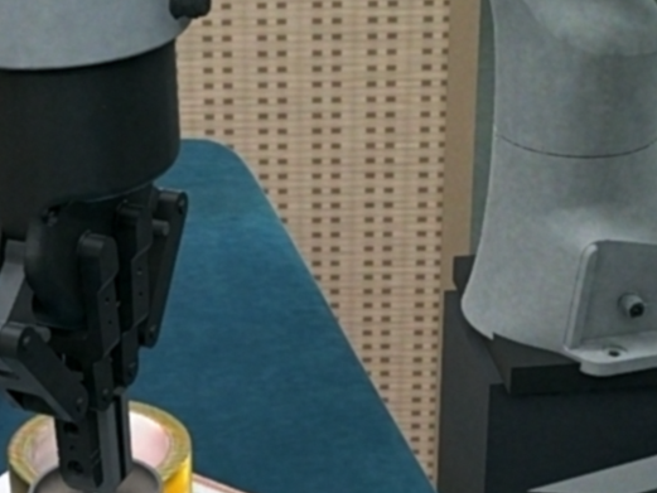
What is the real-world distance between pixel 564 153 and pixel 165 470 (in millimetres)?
372

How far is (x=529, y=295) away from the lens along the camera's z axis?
1.17 m

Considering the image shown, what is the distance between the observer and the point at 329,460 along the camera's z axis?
1.08 meters

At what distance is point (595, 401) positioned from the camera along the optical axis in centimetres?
119.2

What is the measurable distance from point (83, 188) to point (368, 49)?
1430 millimetres

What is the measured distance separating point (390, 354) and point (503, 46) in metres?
1.02

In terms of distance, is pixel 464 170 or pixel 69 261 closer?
pixel 69 261

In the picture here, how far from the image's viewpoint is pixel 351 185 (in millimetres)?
2017

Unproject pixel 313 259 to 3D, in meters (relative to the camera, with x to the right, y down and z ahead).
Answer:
(-0.018, 0.015, 2.057)

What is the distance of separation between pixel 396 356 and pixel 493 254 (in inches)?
36.86

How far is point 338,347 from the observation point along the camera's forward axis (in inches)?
47.72

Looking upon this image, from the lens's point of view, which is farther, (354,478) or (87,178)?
(354,478)

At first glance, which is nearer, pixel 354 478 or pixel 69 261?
pixel 69 261

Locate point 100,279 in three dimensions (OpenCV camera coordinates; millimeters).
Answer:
(-75, 11, 561)

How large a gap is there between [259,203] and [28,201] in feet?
2.95

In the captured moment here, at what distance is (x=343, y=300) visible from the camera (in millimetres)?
2083

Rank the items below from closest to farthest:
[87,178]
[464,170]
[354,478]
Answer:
[87,178] → [354,478] → [464,170]

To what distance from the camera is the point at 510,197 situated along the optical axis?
1.17 m

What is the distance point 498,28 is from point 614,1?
0.08 meters

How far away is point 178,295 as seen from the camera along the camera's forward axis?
4.204 ft

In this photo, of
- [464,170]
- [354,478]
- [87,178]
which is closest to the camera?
[87,178]

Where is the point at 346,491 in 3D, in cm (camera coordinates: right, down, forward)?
(1.0, 14.9, 105.0)

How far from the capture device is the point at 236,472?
1066 mm
